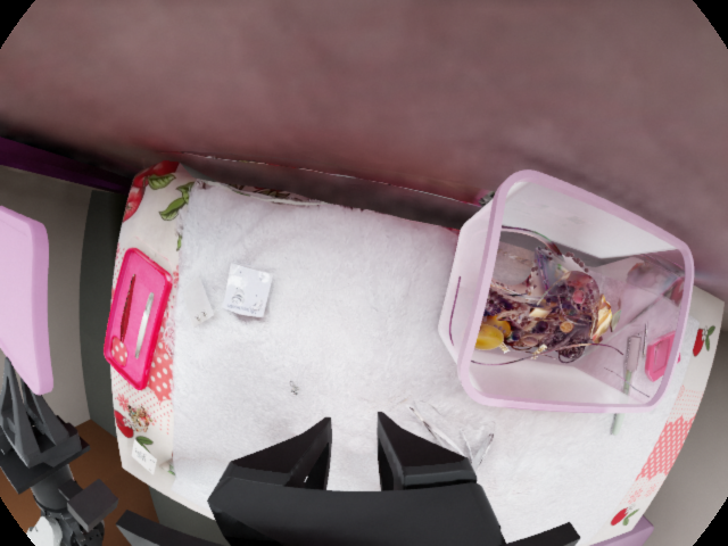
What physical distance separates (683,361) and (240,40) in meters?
0.524

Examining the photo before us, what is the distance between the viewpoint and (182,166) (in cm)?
24.7

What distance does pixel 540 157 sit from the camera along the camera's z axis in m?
0.124

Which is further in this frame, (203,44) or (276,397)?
(276,397)

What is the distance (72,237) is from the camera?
3.257 ft

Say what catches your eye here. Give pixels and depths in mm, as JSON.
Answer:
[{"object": "square earring card", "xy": [240, 299], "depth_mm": 231}]

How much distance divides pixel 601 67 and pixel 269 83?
5.30 inches

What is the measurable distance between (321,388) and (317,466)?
0.429ft

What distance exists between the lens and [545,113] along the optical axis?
88mm

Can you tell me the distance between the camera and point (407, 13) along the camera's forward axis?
0.199ft

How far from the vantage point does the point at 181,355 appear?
250 mm

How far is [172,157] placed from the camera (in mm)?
281

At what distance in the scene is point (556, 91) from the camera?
7.3 cm

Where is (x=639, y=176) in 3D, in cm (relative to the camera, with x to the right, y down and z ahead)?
(13.7, -4.8, 9.5)

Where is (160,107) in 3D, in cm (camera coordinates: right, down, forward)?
(-13.7, -11.2, 14.3)

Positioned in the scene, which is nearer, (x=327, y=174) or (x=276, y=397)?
(x=276, y=397)

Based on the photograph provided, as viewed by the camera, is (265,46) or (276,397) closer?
(265,46)

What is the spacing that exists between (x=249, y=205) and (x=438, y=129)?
0.177 m
